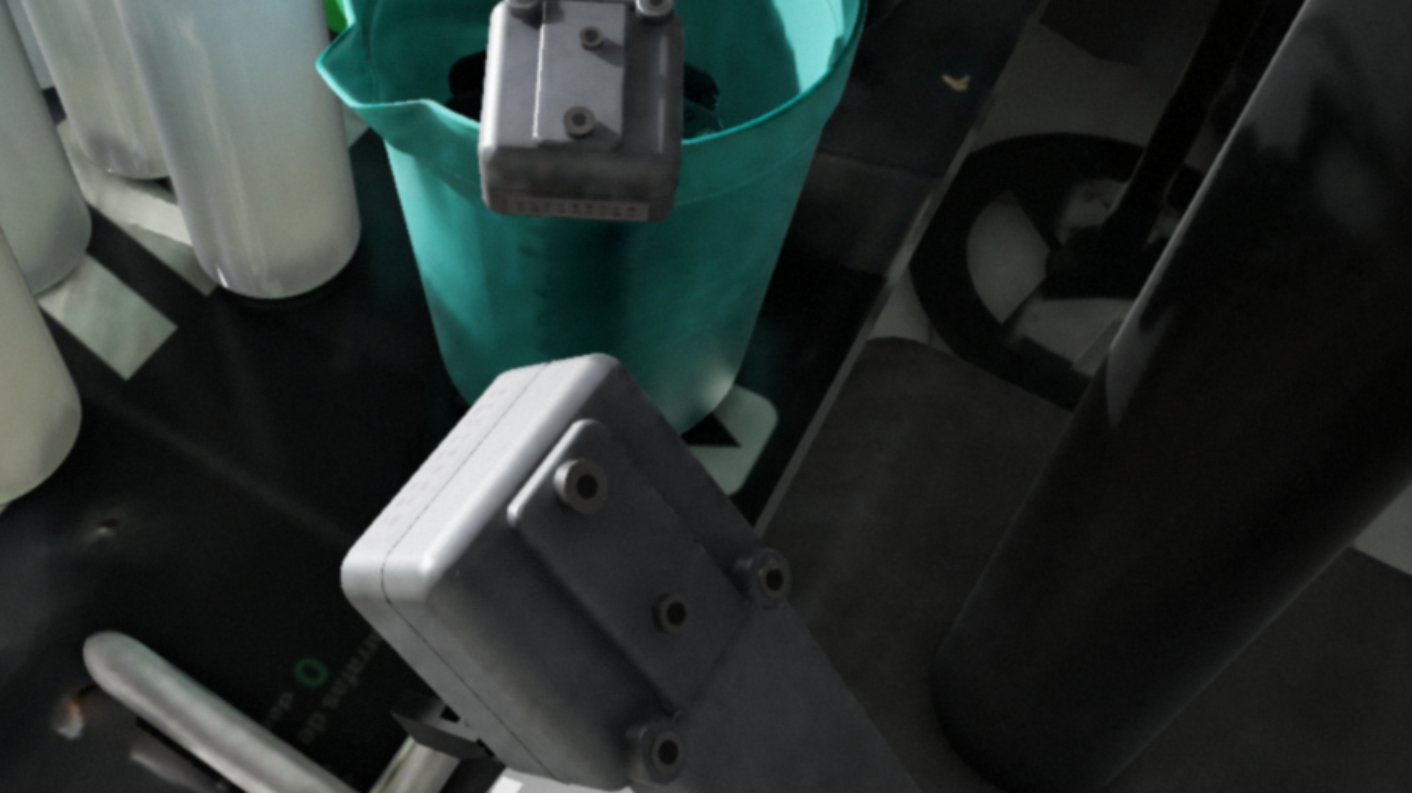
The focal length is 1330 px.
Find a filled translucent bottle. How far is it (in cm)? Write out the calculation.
Pixel: (267, 156)
Edge pixels: (133, 63), (323, 3)
Span in the image = √((323 - 133)² + (63 - 3)²) = 199 px
Actual span ≈ 6.7 cm
Distance from the camera = focal length × actual span / span in the image = 1330 × 6.7 / 199 = 44.8 cm
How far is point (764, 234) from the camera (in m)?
0.412
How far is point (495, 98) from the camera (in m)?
0.279
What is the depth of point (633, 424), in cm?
17.5
